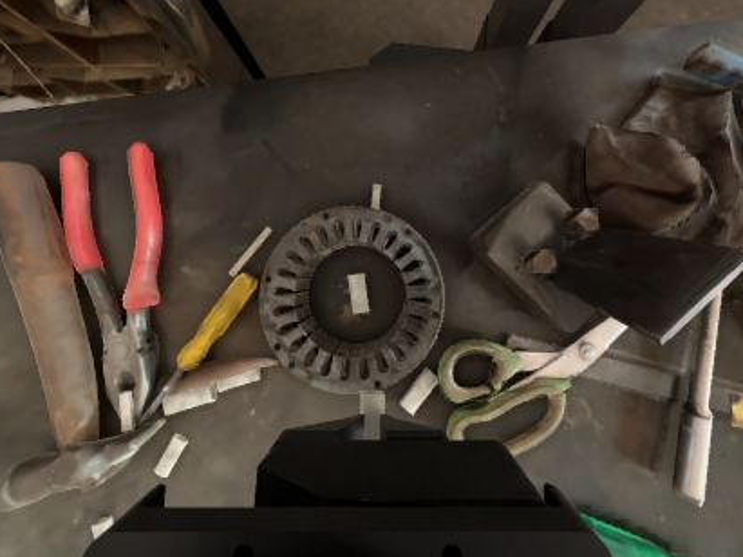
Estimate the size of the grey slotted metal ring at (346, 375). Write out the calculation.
Real size ≈ 12.9 cm
Edge pixels: (351, 206), (351, 394)
Apparent size = 394 − 206 = 188 px
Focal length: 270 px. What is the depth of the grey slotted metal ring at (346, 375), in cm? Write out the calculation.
Distance = focal length × real size / apparent size = 270 × 12.9 / 188 = 18.5 cm
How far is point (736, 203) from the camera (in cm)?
18.2
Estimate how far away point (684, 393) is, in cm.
20.4
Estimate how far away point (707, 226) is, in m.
0.19
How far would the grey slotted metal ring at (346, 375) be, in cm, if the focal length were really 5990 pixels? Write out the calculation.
Distance = focal length × real size / apparent size = 5990 × 12.9 / 188 = 411.0 cm
